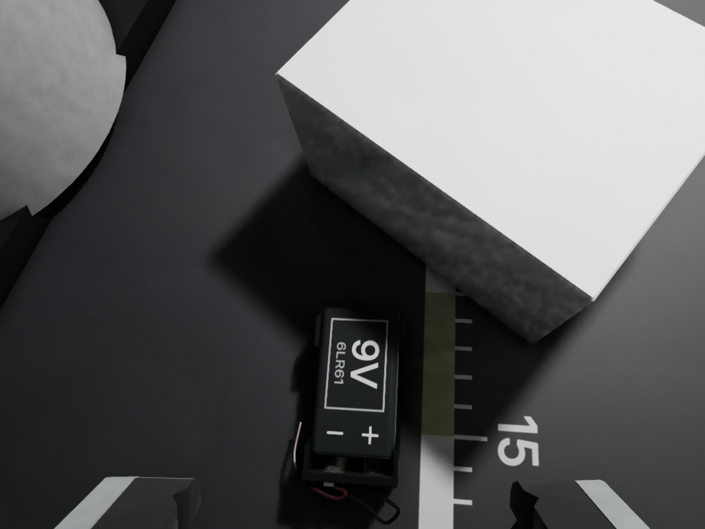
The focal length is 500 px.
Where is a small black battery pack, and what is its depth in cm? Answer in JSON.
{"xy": [356, 399], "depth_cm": 15.6}
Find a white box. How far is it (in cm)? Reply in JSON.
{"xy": [526, 158], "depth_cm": 13.0}
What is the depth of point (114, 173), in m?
0.212
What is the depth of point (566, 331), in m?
0.176
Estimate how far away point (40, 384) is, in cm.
18.7
